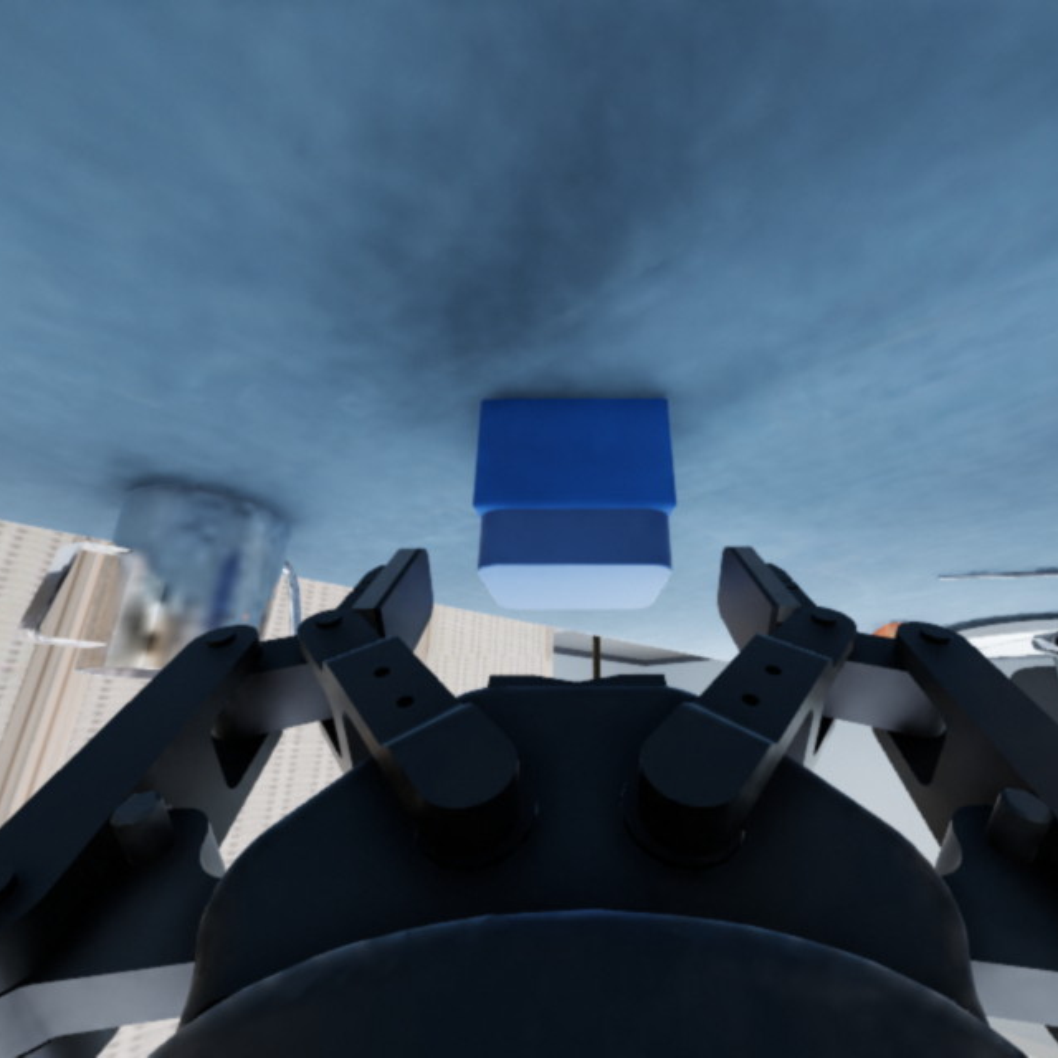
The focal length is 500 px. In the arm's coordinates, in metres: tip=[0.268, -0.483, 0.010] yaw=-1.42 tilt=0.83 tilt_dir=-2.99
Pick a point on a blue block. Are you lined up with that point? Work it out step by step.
Blue block: pixel (564, 483)
Where the gripper would land if it went straight down: (574, 516)
Offset right in the image ≈ -0.003 m
Offset up in the image ≈ 0.008 m
Image right, in the arm's axes = (cos(yaw), sin(yaw)) = (cos(-1.42), sin(-1.42)) = (0.150, -0.989)
Image up, in the arm's axes = (-sin(yaw), cos(yaw)) = (0.989, 0.150)
Move = offset right × image right + offset up × image up = -0.003 × (0.150, -0.989) + 0.008 × (0.989, 0.150) = (0.007, 0.004) m
New position = tip + move = (0.268, -0.483) + (0.007, 0.004) = (0.275, -0.479) m
Distance to move = √(0.007² + 0.004²) = 0.008 m
Lined up (within 0.02 m)? 0.008 < 0.02, so yes
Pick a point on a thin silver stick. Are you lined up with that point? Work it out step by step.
Thin silver stick: pixel (981, 576)
Where the gripper would land if it went straight down: (574, 516)
Offset right in the image ≈ 0.291 m
Offset up in the image ≈ -0.199 m
Image right, in the arm's axes = (cos(yaw), sin(yaw)) = (cos(-1.42), sin(-1.42)) = (0.150, -0.989)
Image up, in the arm's axes = (-sin(yaw), cos(yaw)) = (0.989, 0.150)
Move = offset right × image right + offset up × image up = 0.291 × (0.150, -0.989) + (-0.199) × (0.989, 0.150) = (-0.153, -0.318) m
New position = tip + move = (0.268, -0.483) + (-0.153, -0.318) = (0.115, -0.801) m
Distance to move = √((-0.153)² + (-0.318)²) = 0.353 m
Lined up (within 0.02 m)? 0.353 ≥ 0.02, so no
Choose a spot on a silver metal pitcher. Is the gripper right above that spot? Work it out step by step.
Silver metal pitcher: pixel (171, 534)
Where the gripper would land if it went straight down: (574, 516)
Offset right in the image ≈ -0.174 m
Offset up in the image ≈ -0.055 m
Image right, in the arm's axes = (cos(yaw), sin(yaw)) = (cos(-1.42), sin(-1.42)) = (0.150, -0.989)
Image up, in the arm's axes = (-sin(yaw), cos(yaw)) = (0.989, 0.150)
Move = offset right × image right + offset up × image up = -0.174 × (0.150, -0.989) + (-0.055) × (0.989, 0.150) = (-0.080, 0.164) m
New position = tip + move = (0.268, -0.483) + (-0.080, 0.164) = (0.188, -0.319) m
Distance to move = √((-0.080)² + 0.164²) = 0.182 m
Lined up (within 0.02 m)? 0.182 ≥ 0.02, so no
